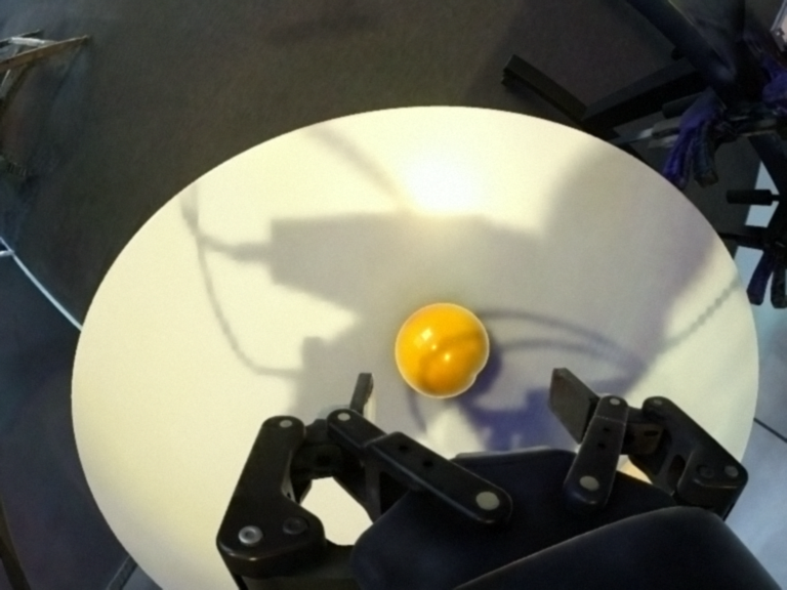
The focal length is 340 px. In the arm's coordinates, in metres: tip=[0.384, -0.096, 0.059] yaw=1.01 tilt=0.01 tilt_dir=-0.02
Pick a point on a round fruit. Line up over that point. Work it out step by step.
Round fruit: pixel (435, 336)
Going straight down, the gripper lands at: (454, 360)
Error right in the image ≈ -0.010 m
Error up in the image ≈ 0.012 m
Image right, in the arm's axes = (cos(yaw), sin(yaw)) = (cos(1.01), sin(1.01)) = (0.532, 0.847)
Image up, in the arm's axes = (-sin(yaw), cos(yaw)) = (-0.847, 0.532)
Move = error right × image right + error up × image up = -0.010 × (0.532, 0.847) + 0.012 × (-0.847, 0.532) = (-0.015, -0.002) m
Goal = tip + move = (0.384, -0.096) + (-0.015, -0.002) = (0.369, -0.098) m
Distance to move = √((-0.015)² + (-0.002)²) = 0.015 m
Already lined up (within 0.02 m)? 0.015 < 0.02, so yes
